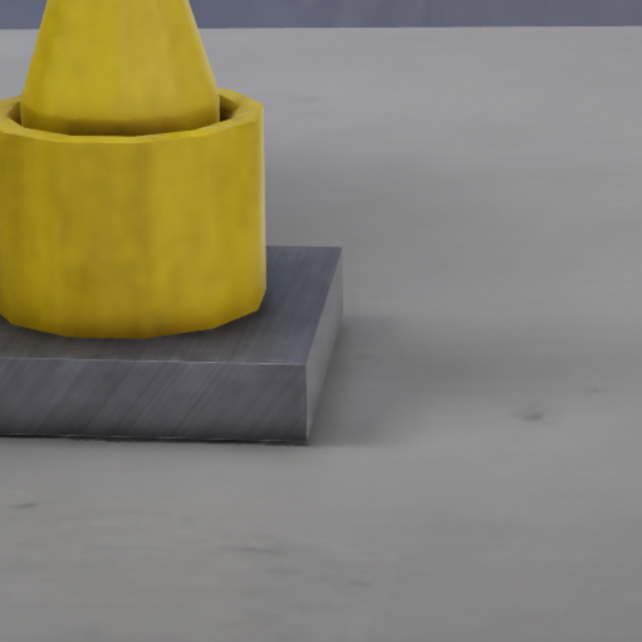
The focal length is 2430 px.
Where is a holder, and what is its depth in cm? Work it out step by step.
Position in the image: (128, 274)
Edges: (111, 436), (118, 137)
Size in the image = √((118 - 111)² + (436 - 137)²) = 299 px
Actual size ≈ 4.4 cm
Distance from the camera = focal length · actual size / size in the image = 2430 · 4.4 / 299 = 35.8 cm
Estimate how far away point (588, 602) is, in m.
0.299
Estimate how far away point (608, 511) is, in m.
0.328
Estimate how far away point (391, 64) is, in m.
0.615
